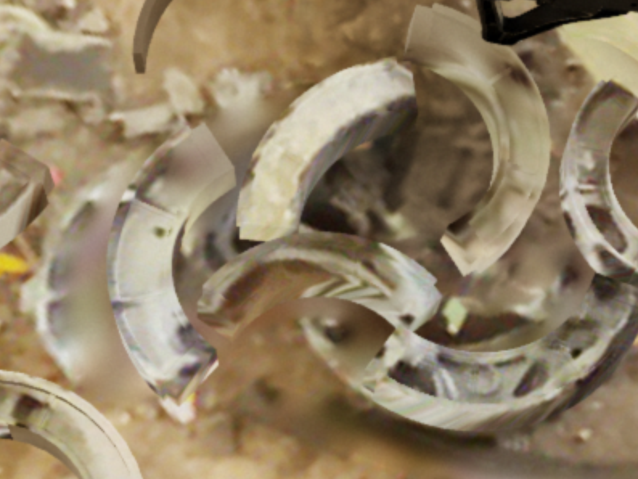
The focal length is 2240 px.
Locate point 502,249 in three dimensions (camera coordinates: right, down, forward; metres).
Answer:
(0.076, 0.004, 0.930)

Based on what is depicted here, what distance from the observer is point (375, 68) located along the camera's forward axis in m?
0.94

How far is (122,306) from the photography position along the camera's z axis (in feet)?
2.98

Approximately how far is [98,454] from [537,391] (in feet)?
0.58

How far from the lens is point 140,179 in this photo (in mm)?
923

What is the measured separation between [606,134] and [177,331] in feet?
0.66

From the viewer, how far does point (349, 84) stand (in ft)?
3.10

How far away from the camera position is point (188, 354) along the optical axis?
897mm

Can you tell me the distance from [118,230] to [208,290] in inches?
1.76

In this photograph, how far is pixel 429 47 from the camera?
0.95 meters

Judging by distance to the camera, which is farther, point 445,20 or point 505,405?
point 445,20

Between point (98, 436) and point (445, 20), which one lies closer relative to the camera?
point (98, 436)

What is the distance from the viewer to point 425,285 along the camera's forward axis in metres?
0.92

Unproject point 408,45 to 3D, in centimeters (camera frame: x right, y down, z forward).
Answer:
(3.8, -8.2, 95.2)

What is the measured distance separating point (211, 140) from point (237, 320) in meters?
0.08

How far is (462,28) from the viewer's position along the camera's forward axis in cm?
95.6

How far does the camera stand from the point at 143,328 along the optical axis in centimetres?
90.4

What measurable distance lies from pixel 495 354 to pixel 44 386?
18.1 centimetres

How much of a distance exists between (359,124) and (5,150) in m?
0.15

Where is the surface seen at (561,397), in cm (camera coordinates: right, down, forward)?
(9.7, 6.3, 89.7)

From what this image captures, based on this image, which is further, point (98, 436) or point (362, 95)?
point (362, 95)
